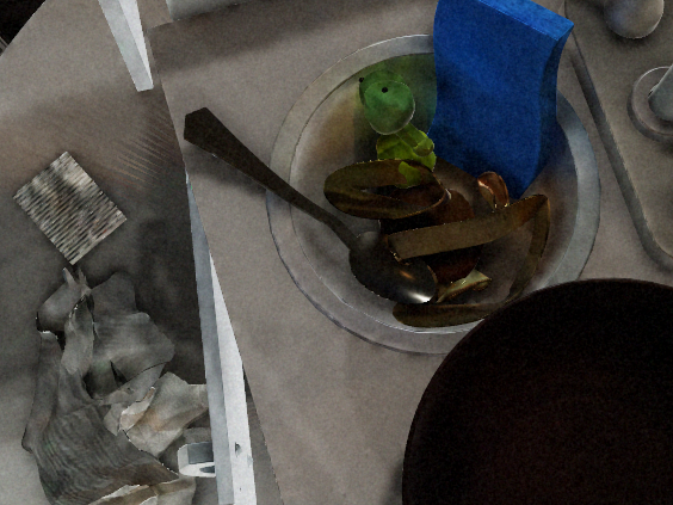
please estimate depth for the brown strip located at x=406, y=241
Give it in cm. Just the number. 61.7
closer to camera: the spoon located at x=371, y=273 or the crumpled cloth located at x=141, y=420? spoon
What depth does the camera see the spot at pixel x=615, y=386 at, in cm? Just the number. 54.9
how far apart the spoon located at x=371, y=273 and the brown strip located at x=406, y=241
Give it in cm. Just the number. 2.4
